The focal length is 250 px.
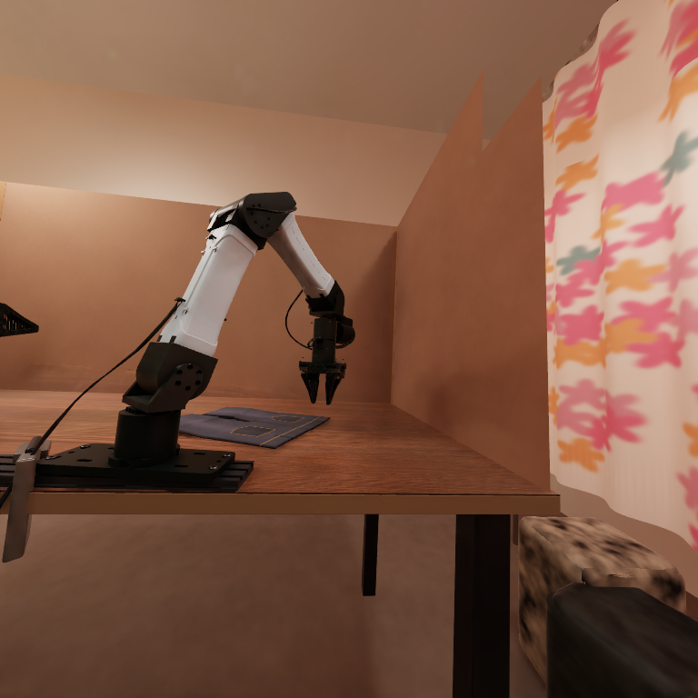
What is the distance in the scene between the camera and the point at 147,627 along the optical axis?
816 millimetres

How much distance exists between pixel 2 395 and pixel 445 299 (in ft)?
4.601

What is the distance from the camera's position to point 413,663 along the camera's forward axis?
755mm

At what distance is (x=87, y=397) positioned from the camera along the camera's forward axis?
843 millimetres

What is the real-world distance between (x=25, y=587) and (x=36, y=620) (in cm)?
21.2

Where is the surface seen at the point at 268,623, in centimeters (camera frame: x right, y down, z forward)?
(-27.6, 94.0, 85.0)

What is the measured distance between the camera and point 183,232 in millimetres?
1028

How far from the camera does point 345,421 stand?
0.683 m

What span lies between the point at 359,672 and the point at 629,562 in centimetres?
80.8

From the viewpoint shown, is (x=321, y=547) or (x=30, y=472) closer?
(x=30, y=472)

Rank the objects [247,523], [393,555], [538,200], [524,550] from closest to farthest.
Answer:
[538,200] < [524,550] < [393,555] < [247,523]

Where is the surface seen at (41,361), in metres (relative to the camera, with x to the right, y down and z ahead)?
(-1.168, 0.047, 0.940)

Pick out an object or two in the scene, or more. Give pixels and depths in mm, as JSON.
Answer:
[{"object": "denim trousers", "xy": [265, 433], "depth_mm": 505}]

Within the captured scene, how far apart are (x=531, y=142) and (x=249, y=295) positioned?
3.168ft

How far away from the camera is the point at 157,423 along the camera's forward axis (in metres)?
0.295

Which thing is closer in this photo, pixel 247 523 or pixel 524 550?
pixel 524 550

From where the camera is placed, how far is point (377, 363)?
1084mm

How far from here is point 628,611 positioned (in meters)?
0.556
